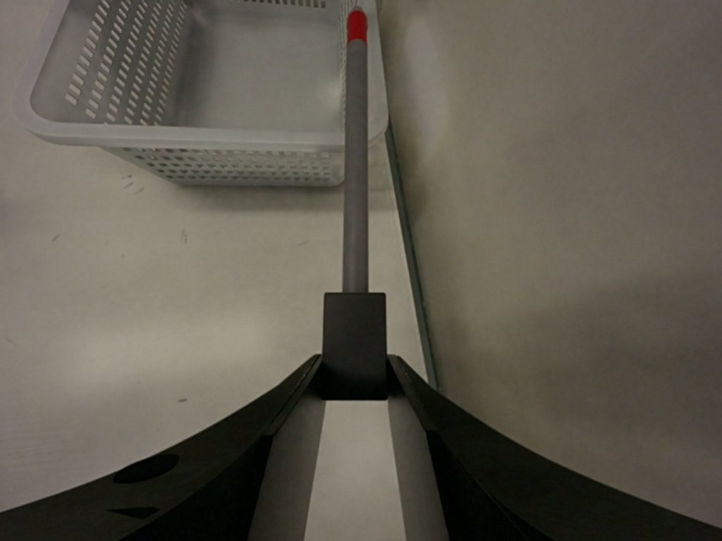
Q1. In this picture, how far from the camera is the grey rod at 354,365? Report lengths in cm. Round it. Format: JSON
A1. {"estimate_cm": 10}

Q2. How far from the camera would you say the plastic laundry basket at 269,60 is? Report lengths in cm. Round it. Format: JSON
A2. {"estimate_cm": 34}

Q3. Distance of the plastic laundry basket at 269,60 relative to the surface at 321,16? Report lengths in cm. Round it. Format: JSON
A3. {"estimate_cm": 11}

